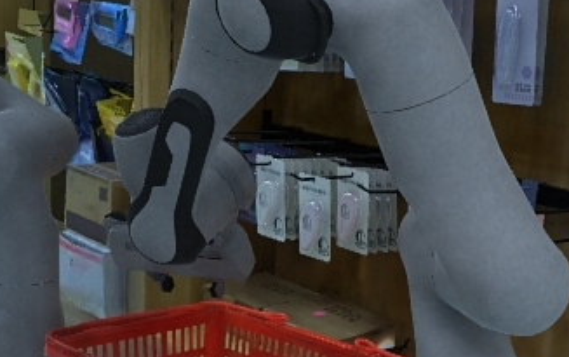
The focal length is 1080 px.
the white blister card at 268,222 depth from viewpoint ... 5.8 feet.
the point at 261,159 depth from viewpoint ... 5.8 feet.
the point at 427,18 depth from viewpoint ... 3.2 feet.
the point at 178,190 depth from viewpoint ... 4.1 feet.
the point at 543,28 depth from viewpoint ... 4.8 feet.
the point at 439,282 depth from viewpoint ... 3.5 feet.
